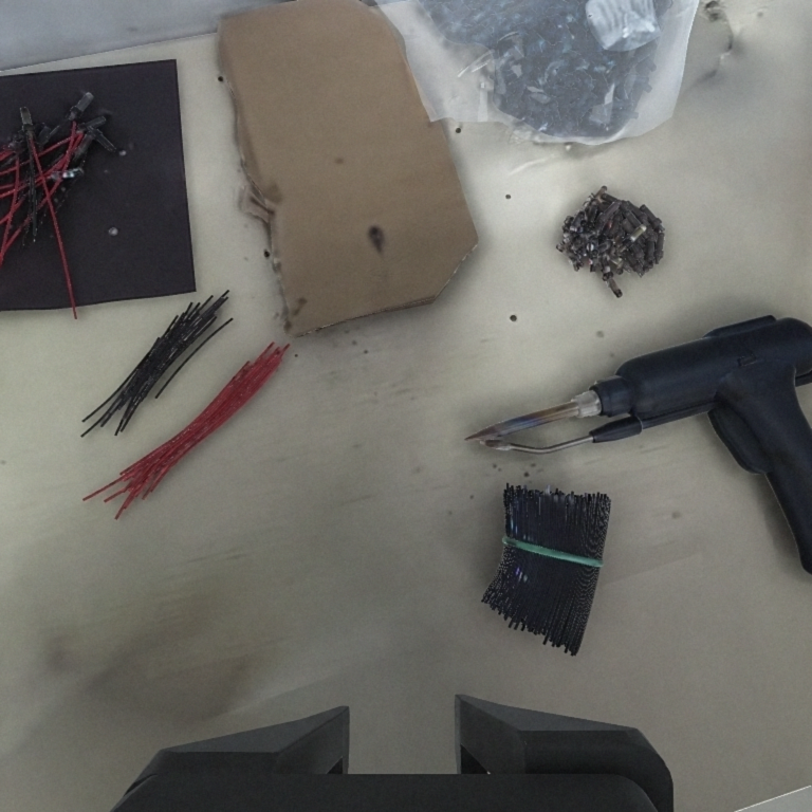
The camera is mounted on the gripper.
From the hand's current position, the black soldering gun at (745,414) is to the right.
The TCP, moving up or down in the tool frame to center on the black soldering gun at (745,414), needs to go 8.9cm up.
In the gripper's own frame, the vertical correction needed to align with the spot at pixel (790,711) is 5.8cm down.
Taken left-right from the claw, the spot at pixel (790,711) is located 19.1cm right.
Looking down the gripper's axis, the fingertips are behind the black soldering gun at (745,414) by 12.3cm.
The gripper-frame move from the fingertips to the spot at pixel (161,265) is 13.4cm left, 17.2cm up and 14.2cm forward.
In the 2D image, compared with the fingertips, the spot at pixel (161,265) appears higher.
